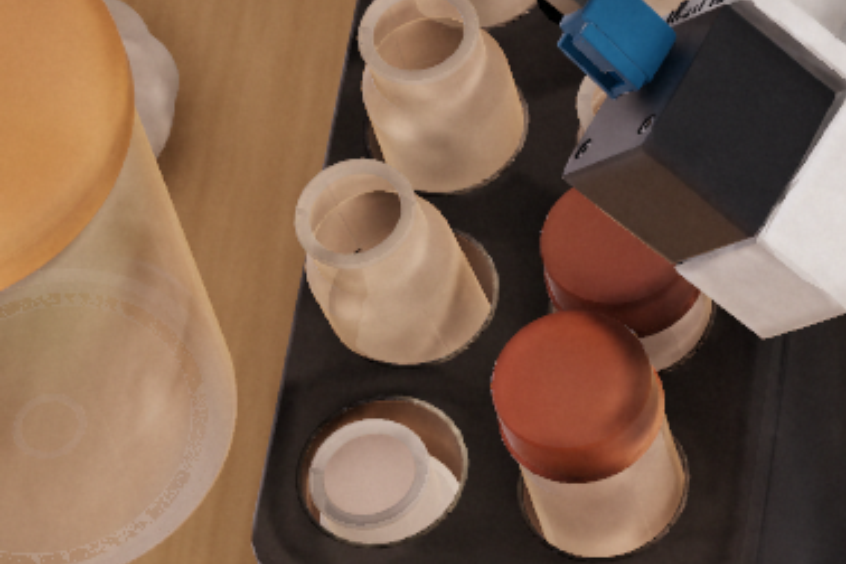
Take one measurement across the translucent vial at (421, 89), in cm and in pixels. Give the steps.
Actual size: about 2.9 cm
Edges: (367, 108), (507, 61)
Apparent size = sqrt((507 - 367)^2 + (108 - 61)^2) = 148 px
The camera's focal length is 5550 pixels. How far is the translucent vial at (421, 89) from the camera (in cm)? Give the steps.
Depth = focal length * actual size / apparent size = 5550 * 2.9 / 148 = 108.8 cm
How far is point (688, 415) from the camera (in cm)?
106.3
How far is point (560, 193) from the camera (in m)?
1.09
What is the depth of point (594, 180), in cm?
88.1
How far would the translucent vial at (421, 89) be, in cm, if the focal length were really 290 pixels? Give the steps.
Depth = focal length * actual size / apparent size = 290 * 2.9 / 148 = 5.7 cm
